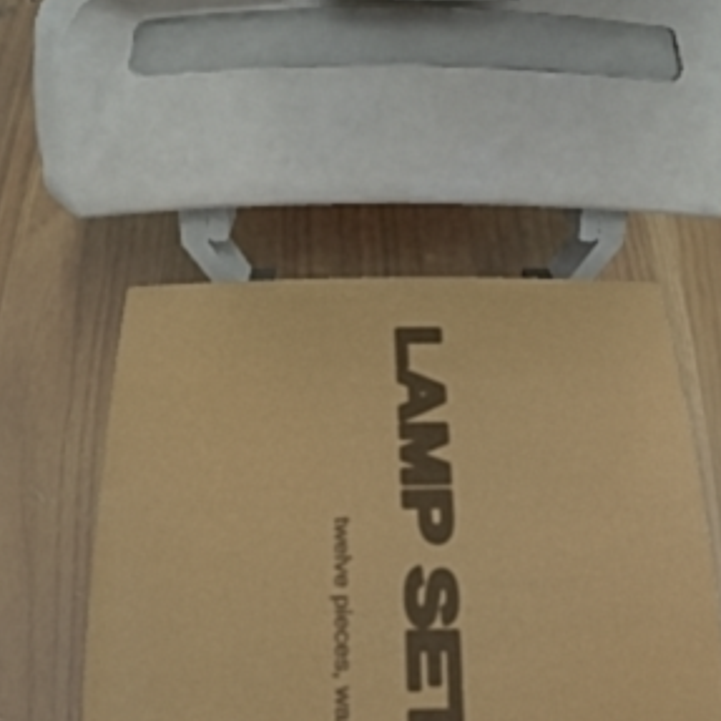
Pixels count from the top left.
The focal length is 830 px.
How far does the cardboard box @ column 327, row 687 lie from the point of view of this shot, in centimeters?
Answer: The cardboard box @ column 327, row 687 sits about 16.9 centimeters away.
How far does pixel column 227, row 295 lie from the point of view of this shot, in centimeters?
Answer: Pixel column 227, row 295 sits about 22.6 centimeters away.
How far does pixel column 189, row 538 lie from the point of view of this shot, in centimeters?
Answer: Pixel column 189, row 538 sits about 18.8 centimeters away.
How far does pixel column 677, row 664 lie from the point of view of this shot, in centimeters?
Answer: Pixel column 677, row 664 sits about 17.1 centimeters away.
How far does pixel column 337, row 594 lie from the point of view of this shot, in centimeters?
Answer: Pixel column 337, row 594 sits about 18.1 centimeters away.
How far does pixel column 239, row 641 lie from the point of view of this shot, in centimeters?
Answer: Pixel column 239, row 641 sits about 17.5 centimeters away.
